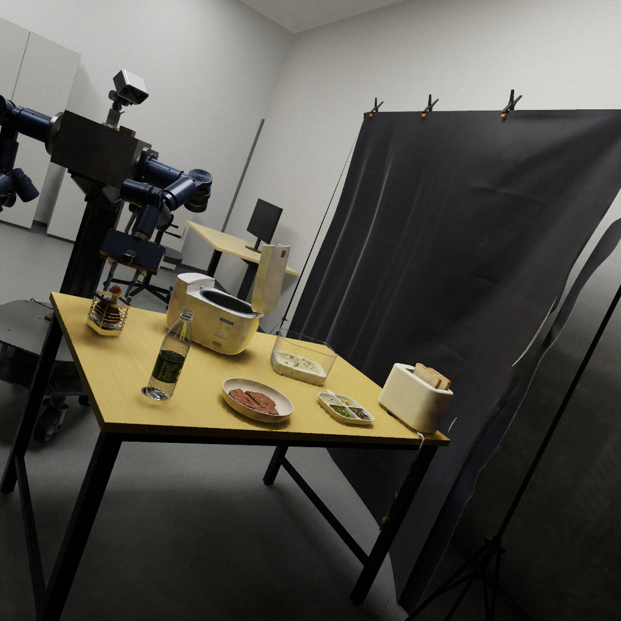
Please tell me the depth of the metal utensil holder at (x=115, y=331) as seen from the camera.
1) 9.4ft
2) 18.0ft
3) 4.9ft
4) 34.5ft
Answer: 3) 4.9ft
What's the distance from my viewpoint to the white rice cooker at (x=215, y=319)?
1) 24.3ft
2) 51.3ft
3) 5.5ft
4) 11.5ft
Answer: 3) 5.5ft
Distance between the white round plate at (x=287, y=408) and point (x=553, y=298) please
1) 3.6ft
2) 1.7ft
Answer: 1) 3.6ft
